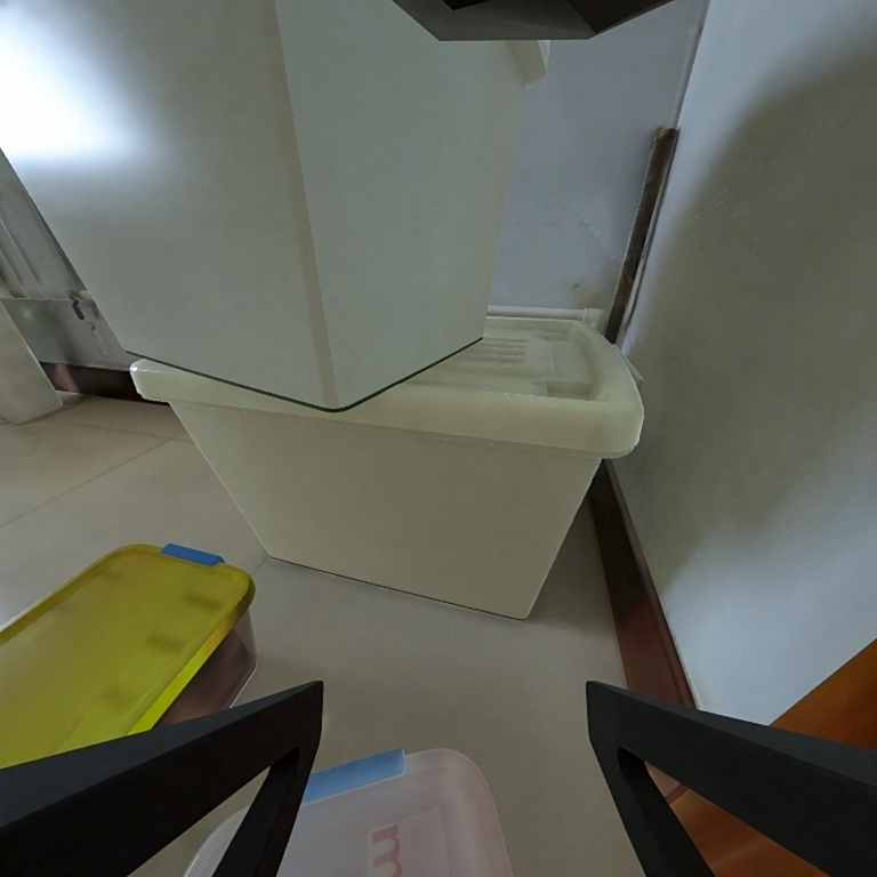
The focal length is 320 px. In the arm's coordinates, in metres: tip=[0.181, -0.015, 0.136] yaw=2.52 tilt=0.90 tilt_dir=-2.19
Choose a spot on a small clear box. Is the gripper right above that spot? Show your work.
Small clear box: pixel (321, 783)
Spot straight below the gripper: (447, 866)
Offset right in the picture ≈ -0.088 m
Offset up in the picture ≈ 0.034 m
Picture right, in the arm's axes = (cos(yaw), sin(yaw)) = (cos(2.52), sin(2.52)) = (-0.813, 0.582)
Picture up, in the arm's axes = (-sin(yaw), cos(yaw)) = (-0.582, -0.813)
Move = offset right × picture right + offset up × picture up = -0.088 × (-0.813, 0.582) + 0.034 × (-0.582, -0.813) = (0.052, -0.079) m
Goal = tip + move = (0.181, -0.015) + (0.052, -0.079) = (0.233, -0.094) m
Distance to move = √(0.052² + (-0.079)²) = 0.095 m
Lined up (within 0.02 m)? 0.095 ≥ 0.02, so no
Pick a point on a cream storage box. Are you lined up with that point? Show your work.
Cream storage box: pixel (504, 537)
Spot straight below the gripper: (447, 866)
Offset right in the picture ≈ 0.075 m
Offset up in the picture ≈ 0.241 m
Picture right, in the arm's axes = (cos(yaw), sin(yaw)) = (cos(2.52), sin(2.52)) = (-0.813, 0.582)
Picture up, in the arm's axes = (-sin(yaw), cos(yaw)) = (-0.582, -0.813)
Move = offset right × picture right + offset up × picture up = 0.075 × (-0.813, 0.582) + 0.241 × (-0.582, -0.813) = (-0.201, -0.152) m
Goal = tip + move = (0.181, -0.015) + (-0.201, -0.152) = (-0.020, -0.167) m
Distance to move = √((-0.201)² + (-0.152)²) = 0.252 m
Lined up (within 0.02 m)? 0.252 ≥ 0.02, so no
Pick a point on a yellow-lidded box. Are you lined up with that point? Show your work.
Yellow-lidded box: pixel (214, 697)
Spot straight below the gripper: (447, 866)
Offset right in the picture ≈ -0.258 m
Offset up in the picture ≈ 0.126 m
Picture right, in the arm's axes = (cos(yaw), sin(yaw)) = (cos(2.52), sin(2.52)) = (-0.813, 0.582)
Picture up, in the arm's axes = (-sin(yaw), cos(yaw)) = (-0.582, -0.813)
Move = offset right × picture right + offset up × picture up = -0.258 × (-0.813, 0.582) + 0.126 × (-0.582, -0.813) = (0.136, -0.253) m
Goal = tip + move = (0.181, -0.015) + (0.136, -0.253) = (0.317, -0.268) m
Distance to move = √(0.136² + (-0.253)²) = 0.287 m
Lined up (within 0.02 m)? 0.287 ≥ 0.02, so no
